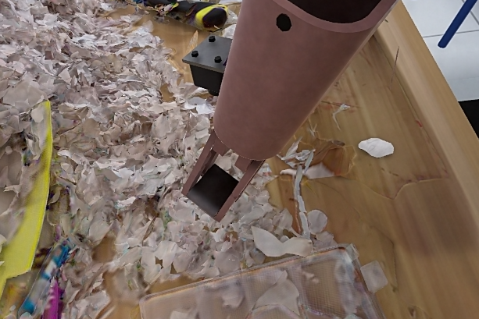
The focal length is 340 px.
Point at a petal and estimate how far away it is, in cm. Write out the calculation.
Location: (266, 239)
Edges: (254, 239), (310, 252)
Span in pixels = √((310 − 254)² + (252 − 239)²) = 57 px
Real span ≈ 4.8 cm
Distance = focal length × real span ÷ span in pixels = 340 × 4.8 ÷ 57 = 28.6 cm
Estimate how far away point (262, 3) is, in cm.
10.2
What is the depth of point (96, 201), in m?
0.307
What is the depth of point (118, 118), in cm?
33.3
